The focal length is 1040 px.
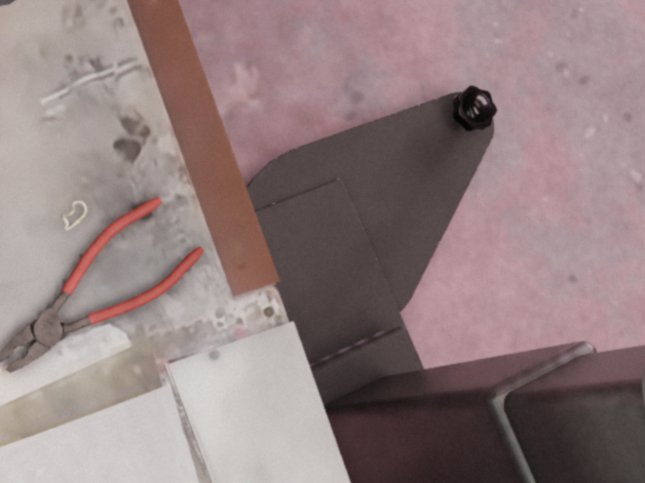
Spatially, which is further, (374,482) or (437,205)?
(437,205)

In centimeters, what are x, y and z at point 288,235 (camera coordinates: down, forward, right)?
(-0.8, 142.9, -4.7)

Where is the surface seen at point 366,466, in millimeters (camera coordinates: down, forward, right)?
(258, 1193, 50)

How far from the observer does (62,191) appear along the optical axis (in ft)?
2.52

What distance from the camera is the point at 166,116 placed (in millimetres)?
802

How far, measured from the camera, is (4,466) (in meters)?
0.72

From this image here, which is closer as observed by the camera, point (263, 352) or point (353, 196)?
point (263, 352)

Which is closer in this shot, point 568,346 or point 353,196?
point 568,346

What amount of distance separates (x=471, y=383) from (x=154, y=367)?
1.001ft

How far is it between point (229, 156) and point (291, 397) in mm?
191

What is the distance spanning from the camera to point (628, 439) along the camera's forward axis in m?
0.70

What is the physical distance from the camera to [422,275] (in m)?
1.48

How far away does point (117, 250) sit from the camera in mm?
772

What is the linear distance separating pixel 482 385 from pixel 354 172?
0.64m

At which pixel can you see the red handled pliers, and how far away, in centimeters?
(50, 322), 73.9 centimeters

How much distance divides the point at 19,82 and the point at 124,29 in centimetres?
8.9

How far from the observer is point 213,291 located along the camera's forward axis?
31.02 inches

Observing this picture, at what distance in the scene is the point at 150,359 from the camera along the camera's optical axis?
0.77 metres
